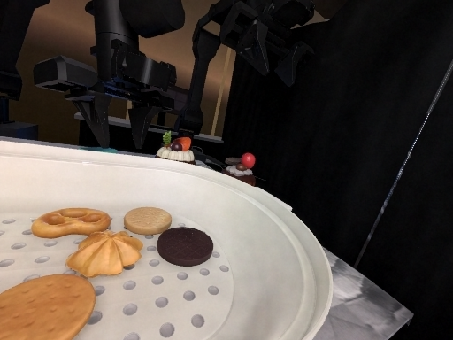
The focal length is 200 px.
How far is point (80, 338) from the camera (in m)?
0.085
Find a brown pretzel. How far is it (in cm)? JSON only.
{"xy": [84, 223], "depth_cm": 15.0}
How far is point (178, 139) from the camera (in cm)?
32.2
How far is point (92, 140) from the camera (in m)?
1.739
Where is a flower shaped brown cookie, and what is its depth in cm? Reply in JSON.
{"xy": [111, 257], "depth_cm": 12.3}
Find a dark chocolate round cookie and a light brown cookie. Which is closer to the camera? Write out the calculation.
Dark chocolate round cookie: pixel (172, 244), depth ≈ 15.2 cm
Light brown cookie: pixel (159, 222), depth ≈ 17.5 cm
Compare the depths: 15.2 < 17.5
Answer: dark chocolate round cookie
